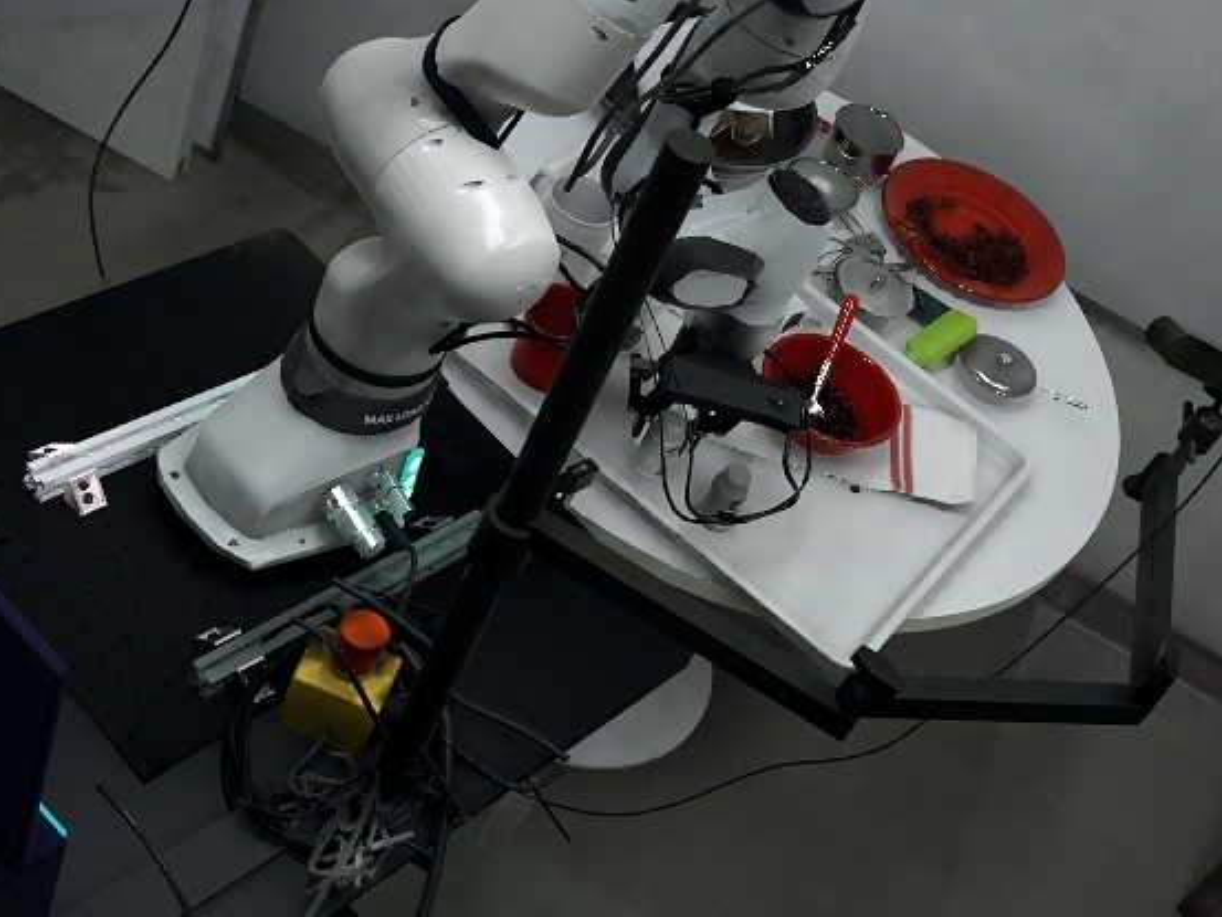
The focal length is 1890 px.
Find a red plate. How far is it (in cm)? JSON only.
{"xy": [911, 177], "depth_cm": 243.7}
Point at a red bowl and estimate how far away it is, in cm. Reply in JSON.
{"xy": [873, 416], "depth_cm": 207.4}
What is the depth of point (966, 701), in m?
1.265
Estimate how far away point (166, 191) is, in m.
2.980
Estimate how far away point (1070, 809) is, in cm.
284.3
